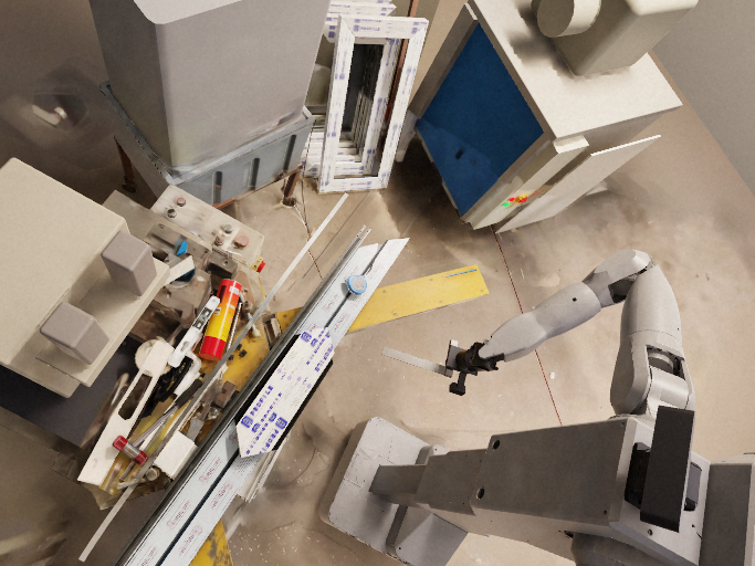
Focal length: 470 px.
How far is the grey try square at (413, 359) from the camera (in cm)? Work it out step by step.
True size ≈ 23.8 cm
Endpoints: (382, 349), (453, 373)
Size in pixels = √((453 − 382)² + (373 − 349)²) = 75 px
Distance from the camera = focal length × true size ÷ size in pixels = 470 × 23.8 ÷ 75 = 149.1 cm
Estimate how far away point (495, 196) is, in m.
2.386
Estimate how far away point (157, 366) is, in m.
1.244
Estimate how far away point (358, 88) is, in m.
2.625
